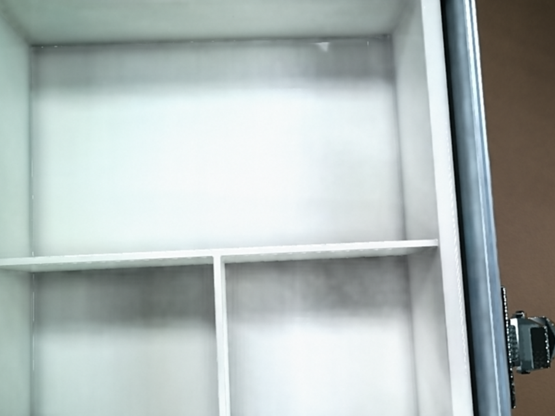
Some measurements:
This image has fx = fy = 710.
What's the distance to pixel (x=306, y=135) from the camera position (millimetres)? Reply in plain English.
The depth of pixel (x=306, y=135) is 249 millimeters.
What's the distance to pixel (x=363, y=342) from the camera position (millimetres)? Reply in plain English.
The depth of pixel (x=363, y=342) is 242 millimeters.
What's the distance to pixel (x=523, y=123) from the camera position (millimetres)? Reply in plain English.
The depth of pixel (x=523, y=123) is 336 millimeters.
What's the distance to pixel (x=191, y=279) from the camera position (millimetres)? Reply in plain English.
The depth of pixel (x=191, y=279) is 241 millimeters.
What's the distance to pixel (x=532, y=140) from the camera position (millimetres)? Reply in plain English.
The depth of pixel (x=532, y=140) is 336 millimeters.
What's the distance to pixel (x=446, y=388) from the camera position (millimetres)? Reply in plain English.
The depth of pixel (x=446, y=388) is 208 millimeters.
